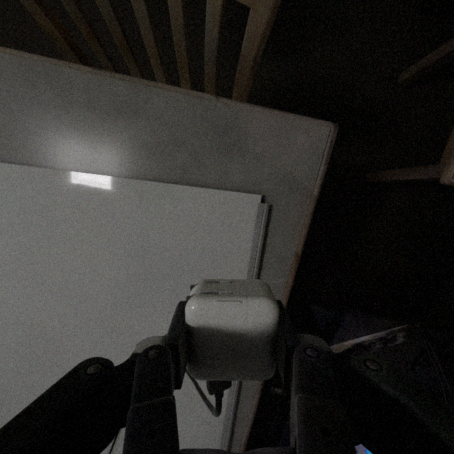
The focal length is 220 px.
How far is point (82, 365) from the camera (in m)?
0.074
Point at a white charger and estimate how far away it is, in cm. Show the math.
Position in the image: (234, 348)
Edges: (185, 330), (277, 330)
Size in the image = 277 - 185 = 92 px
Physical size: about 4.3 cm
Depth = focal length * physical size / size in the image = 220 * 4.3 / 92 = 10.3 cm
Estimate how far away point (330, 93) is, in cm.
102.5
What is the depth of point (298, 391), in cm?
6.5
